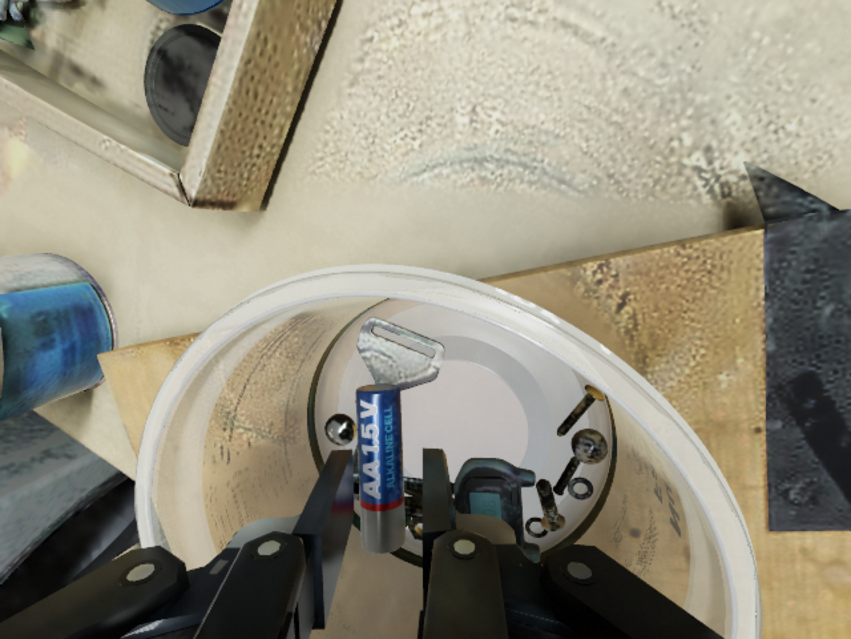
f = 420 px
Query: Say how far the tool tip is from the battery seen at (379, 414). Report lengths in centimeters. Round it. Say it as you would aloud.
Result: Two centimetres.
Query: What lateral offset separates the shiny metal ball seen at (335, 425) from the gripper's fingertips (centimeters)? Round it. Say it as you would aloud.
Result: Two centimetres to the left.
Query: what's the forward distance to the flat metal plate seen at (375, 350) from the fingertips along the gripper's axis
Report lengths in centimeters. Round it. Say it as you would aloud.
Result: Two centimetres.
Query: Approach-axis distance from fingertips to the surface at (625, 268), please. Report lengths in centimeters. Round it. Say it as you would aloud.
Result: One centimetre.
